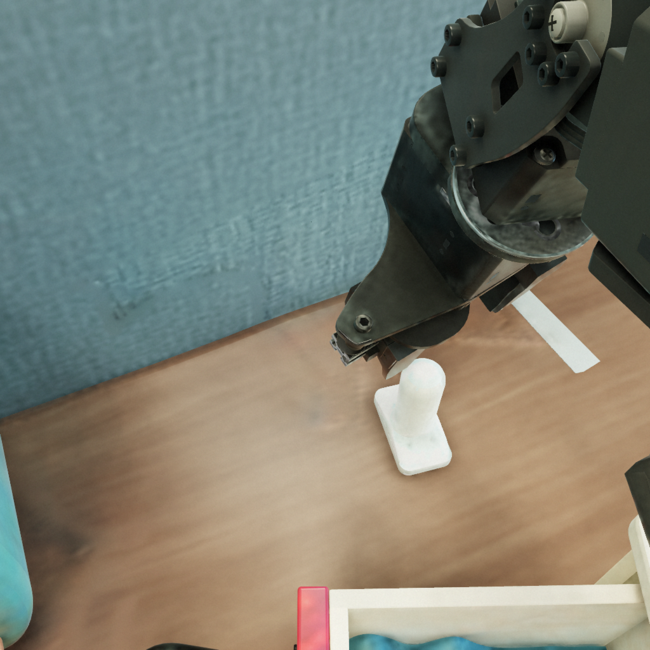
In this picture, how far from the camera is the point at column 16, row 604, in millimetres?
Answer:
258 mm
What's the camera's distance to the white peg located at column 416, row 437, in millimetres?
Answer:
338 mm
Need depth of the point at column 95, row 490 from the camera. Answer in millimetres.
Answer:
332 mm
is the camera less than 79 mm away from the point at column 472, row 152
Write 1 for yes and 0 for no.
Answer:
0
